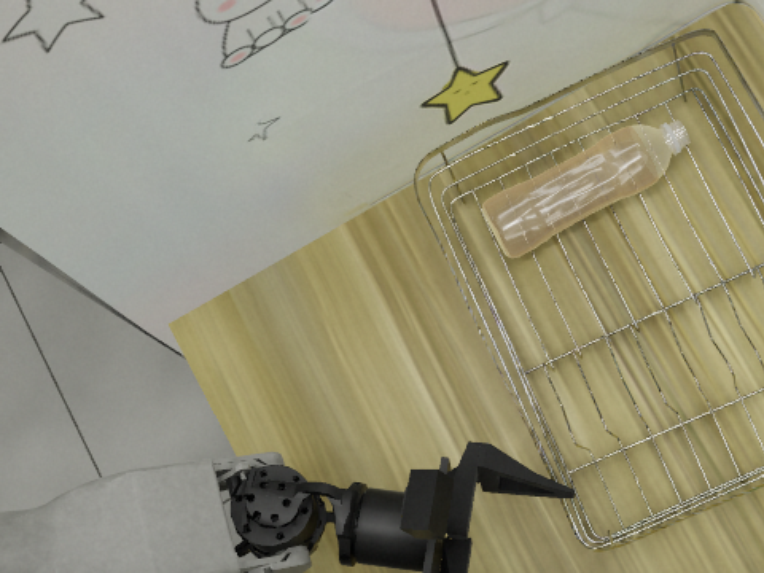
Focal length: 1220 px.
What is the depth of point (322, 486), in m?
0.89
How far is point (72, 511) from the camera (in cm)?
84.7
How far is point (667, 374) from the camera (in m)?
1.17
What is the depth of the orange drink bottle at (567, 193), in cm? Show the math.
Real size ≈ 20.5 cm
Edges: (493, 232), (685, 132)
Size in pixels = √((685 - 493)² + (232 - 132)²) = 216 px
Distance from the camera = focal length × real size / size in pixels = 1220 × 20.5 / 216 = 115.8 cm
